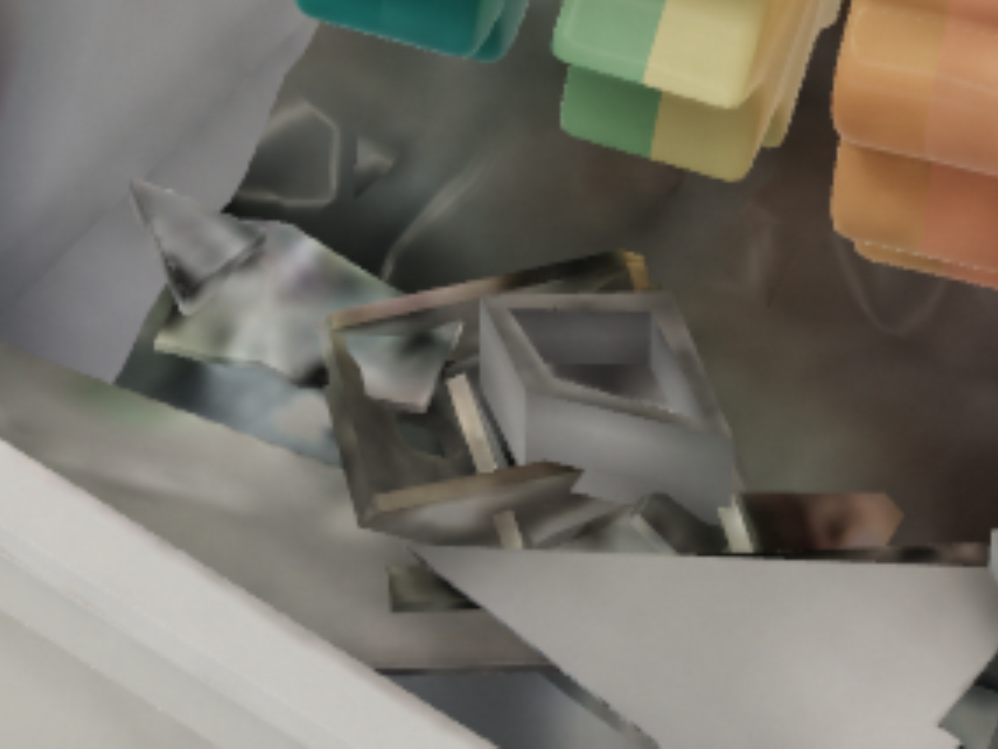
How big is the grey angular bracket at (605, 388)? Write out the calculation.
True size ≈ 3.2 cm
Endpoints: (605, 294), (605, 500)
Size in the image = 500 - 294 = 206 px
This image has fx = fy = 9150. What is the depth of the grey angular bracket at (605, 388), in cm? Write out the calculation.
Depth = focal length * true size / size in the image = 9150 * 3.2 / 206 = 142.1 cm
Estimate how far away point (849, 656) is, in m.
1.38
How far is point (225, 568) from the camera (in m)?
1.41
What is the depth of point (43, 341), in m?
1.60
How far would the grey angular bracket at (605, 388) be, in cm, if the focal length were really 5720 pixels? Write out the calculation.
Depth = focal length * true size / size in the image = 5720 * 3.2 / 206 = 88.9 cm
